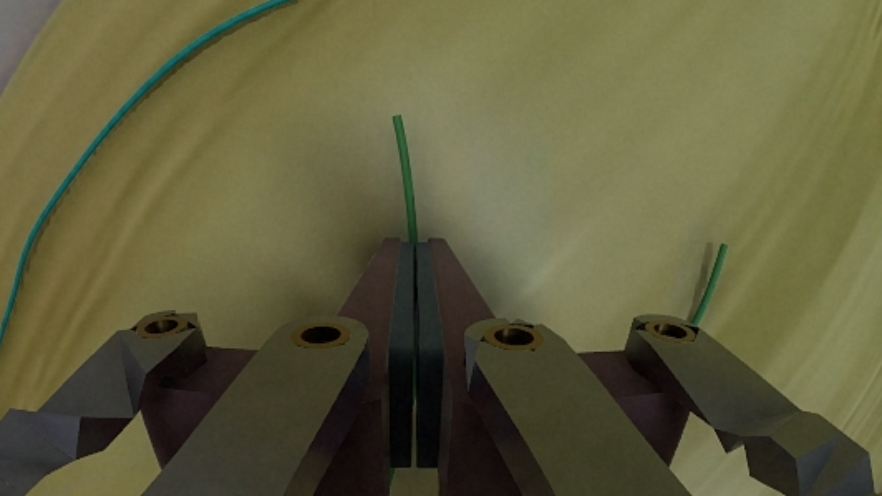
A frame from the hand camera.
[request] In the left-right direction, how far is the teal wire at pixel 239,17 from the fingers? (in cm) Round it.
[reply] Something like 5 cm to the left.
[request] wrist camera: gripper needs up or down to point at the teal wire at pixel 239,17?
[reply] Up, in its own frame.
